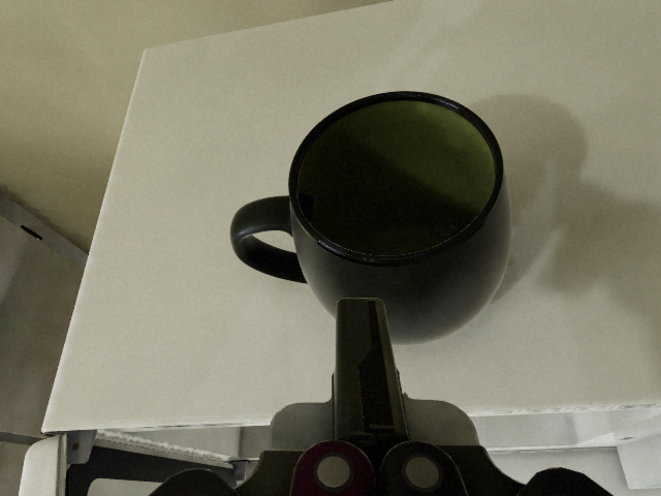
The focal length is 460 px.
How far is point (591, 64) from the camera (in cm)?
33.5
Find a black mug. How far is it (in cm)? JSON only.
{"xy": [412, 199], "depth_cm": 28.2}
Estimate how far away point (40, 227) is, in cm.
104.1
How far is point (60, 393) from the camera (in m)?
0.293
